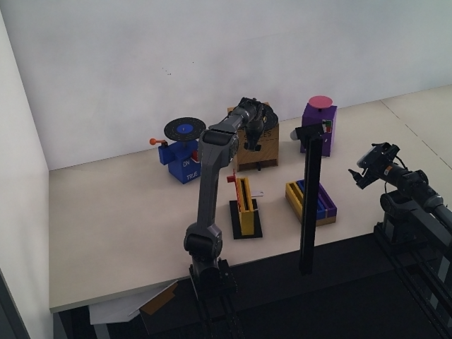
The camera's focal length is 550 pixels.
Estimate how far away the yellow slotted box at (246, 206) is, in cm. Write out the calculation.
Physical size ≈ 20.3 cm
Opposite edges: (244, 177), (250, 238)
Apparent size = √((250 − 244)² + (238 − 177)²) = 61 px
Distance from the camera = focal length × physical size ÷ apparent size = 550 × 20.3 ÷ 61 = 183.0 cm
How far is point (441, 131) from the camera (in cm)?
211.2
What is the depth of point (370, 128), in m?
2.171
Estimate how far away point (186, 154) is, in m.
1.943
